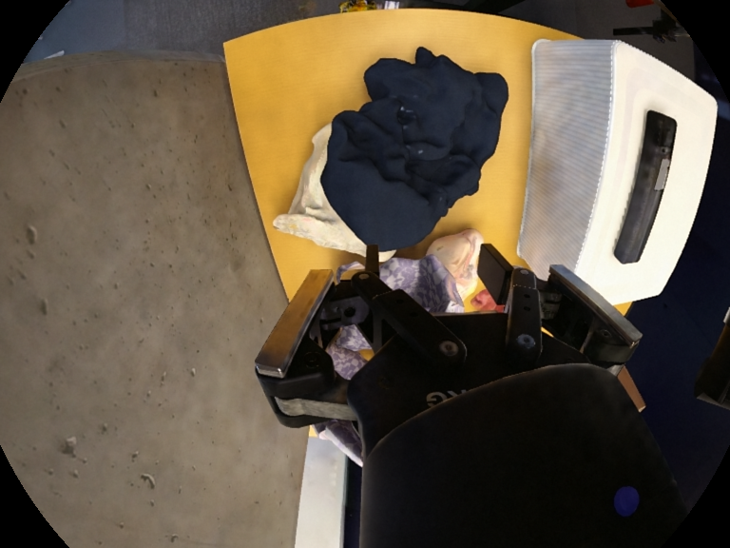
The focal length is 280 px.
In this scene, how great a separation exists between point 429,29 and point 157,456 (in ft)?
1.805

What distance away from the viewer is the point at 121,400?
138 millimetres

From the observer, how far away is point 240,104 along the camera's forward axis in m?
0.316

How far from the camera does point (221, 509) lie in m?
0.212

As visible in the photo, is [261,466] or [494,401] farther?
[261,466]

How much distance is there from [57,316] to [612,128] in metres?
0.484

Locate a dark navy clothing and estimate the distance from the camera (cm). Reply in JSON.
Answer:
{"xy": [457, 122], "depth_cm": 25.4}

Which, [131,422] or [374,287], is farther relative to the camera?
[131,422]

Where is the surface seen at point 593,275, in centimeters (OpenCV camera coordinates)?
(31.4, 0.2, 29.1)

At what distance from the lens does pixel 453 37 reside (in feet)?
0.841

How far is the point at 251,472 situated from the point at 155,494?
0.190 m

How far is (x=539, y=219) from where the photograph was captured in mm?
362

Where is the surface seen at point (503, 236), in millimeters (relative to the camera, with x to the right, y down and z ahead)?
(239, -65, 437)

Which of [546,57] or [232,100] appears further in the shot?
[232,100]

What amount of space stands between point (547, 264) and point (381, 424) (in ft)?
1.322

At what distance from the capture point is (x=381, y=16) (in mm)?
245

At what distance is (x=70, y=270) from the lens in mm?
109

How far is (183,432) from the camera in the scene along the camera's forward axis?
7.89 inches
